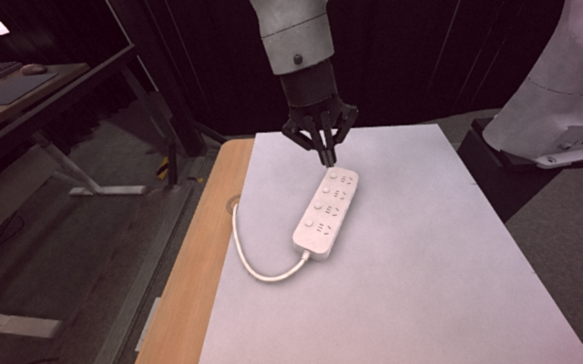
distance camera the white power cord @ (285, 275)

Estimated at 380 mm.

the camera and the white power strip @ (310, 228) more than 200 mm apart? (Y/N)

Y

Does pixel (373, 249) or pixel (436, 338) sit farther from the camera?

It's pixel (373, 249).

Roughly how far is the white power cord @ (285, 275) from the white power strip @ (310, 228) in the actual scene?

Around 89 mm.

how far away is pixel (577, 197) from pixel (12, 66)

I get 2774 mm.

